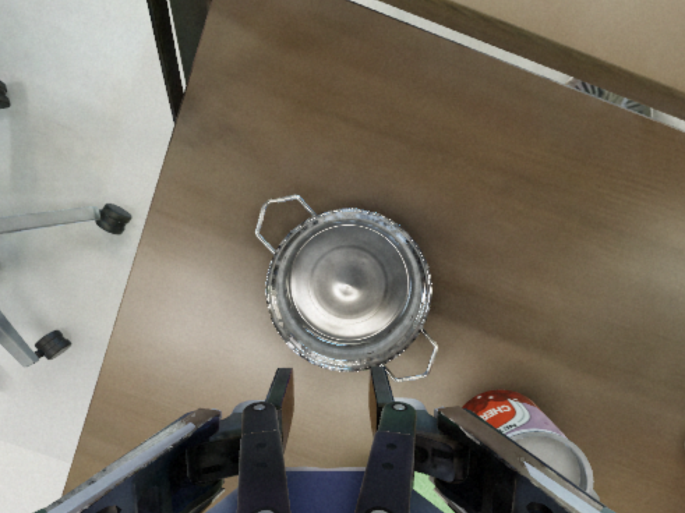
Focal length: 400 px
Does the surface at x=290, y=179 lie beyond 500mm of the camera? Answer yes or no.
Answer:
no
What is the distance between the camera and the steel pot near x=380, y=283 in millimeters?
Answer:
265mm
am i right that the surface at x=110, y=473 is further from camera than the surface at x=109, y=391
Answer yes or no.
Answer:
no
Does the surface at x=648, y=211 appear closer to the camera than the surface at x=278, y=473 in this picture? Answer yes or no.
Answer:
no
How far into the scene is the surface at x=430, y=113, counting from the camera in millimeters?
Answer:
256mm
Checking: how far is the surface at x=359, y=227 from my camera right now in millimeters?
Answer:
263mm
